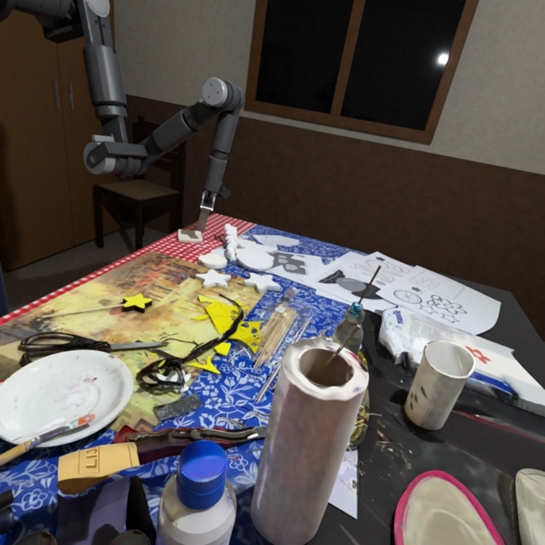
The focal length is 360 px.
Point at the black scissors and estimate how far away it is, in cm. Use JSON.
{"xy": [105, 347], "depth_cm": 54.1}
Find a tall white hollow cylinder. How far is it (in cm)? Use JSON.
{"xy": [296, 428], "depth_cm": 27.8}
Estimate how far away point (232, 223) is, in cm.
118.0
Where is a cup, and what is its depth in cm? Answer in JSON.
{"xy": [453, 372], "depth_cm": 53.3}
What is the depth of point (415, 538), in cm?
36.6
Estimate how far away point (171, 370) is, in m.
0.530
